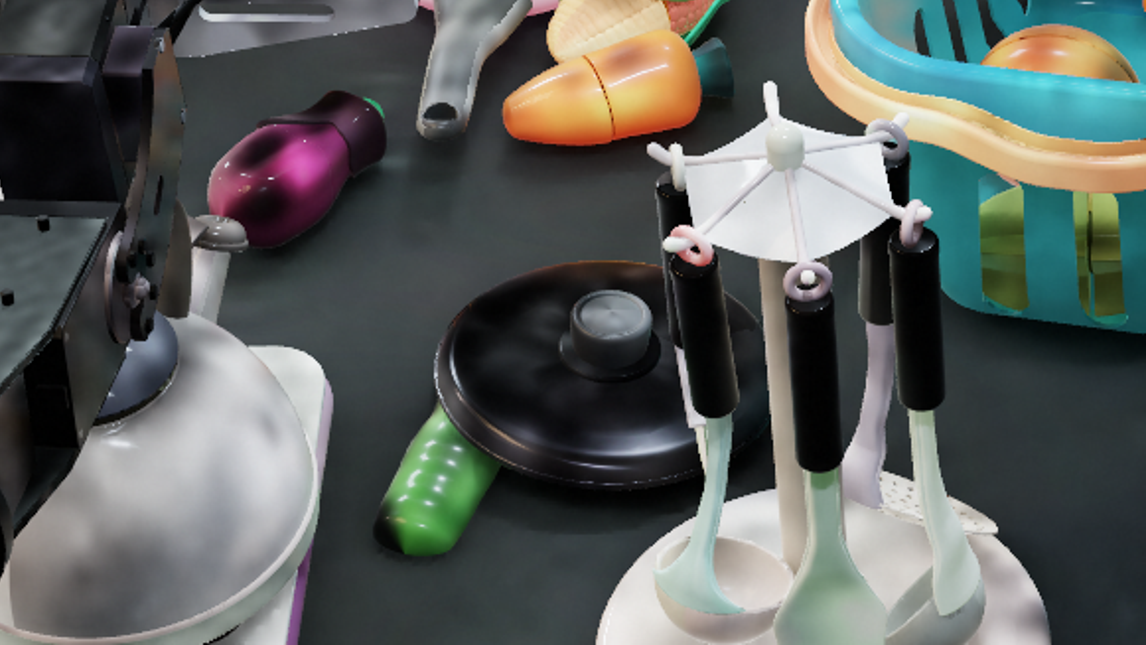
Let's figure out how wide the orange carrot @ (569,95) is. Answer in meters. 0.03 metres
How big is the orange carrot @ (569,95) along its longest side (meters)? 0.08 metres
